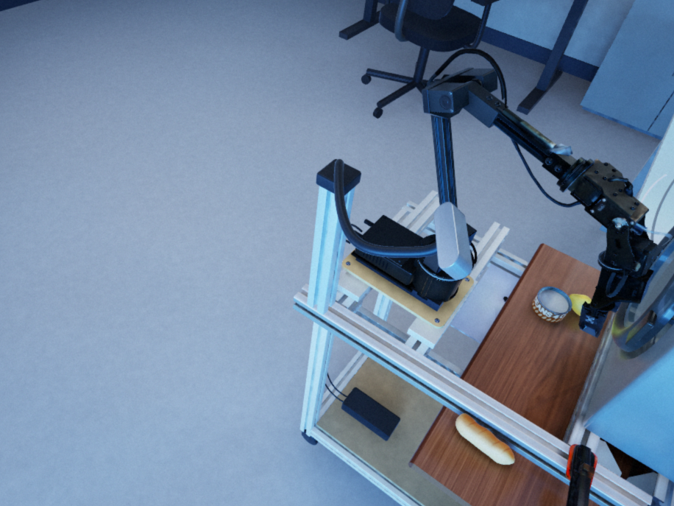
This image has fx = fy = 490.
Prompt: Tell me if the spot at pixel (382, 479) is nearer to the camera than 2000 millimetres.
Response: yes

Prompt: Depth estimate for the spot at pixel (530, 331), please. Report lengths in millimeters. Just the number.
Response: 941

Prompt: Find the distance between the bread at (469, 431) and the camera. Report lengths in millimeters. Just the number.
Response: 765

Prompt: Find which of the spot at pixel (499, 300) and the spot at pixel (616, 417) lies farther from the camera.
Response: spot at pixel (499, 300)

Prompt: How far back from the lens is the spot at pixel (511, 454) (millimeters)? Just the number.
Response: 751

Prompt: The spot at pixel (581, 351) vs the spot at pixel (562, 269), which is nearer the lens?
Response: spot at pixel (581, 351)

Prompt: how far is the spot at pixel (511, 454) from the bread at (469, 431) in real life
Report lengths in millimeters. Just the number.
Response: 69

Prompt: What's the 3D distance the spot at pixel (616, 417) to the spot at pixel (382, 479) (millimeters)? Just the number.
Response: 765

